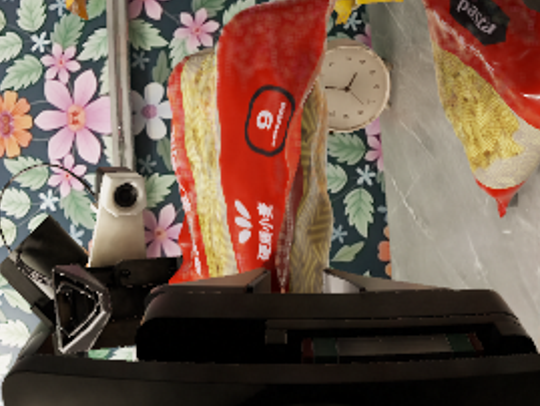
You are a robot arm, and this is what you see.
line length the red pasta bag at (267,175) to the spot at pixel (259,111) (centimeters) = 2.1
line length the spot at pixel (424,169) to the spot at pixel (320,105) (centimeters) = 52.4
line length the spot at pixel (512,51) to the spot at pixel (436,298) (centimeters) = 29.5
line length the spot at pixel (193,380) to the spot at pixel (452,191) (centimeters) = 56.8
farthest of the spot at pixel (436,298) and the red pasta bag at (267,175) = red pasta bag at (267,175)
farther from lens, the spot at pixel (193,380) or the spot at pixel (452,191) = spot at pixel (452,191)
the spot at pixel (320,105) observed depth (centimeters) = 19.2
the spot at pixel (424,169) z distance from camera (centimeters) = 68.8
